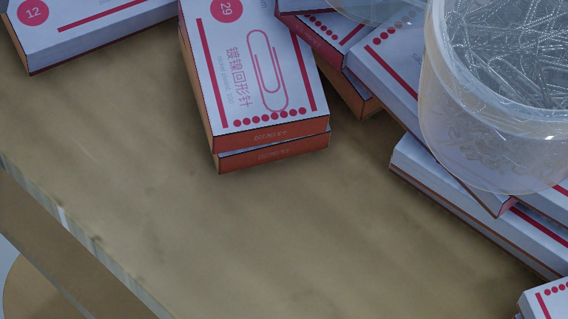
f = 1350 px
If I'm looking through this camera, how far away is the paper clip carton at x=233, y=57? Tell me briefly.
17.0 inches from the camera.
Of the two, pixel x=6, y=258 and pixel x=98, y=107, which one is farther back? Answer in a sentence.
Pixel x=6, y=258 is more distant.
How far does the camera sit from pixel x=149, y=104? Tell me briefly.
Roughly 18.0 inches.
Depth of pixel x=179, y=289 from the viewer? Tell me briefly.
Looks like 16.9 inches.
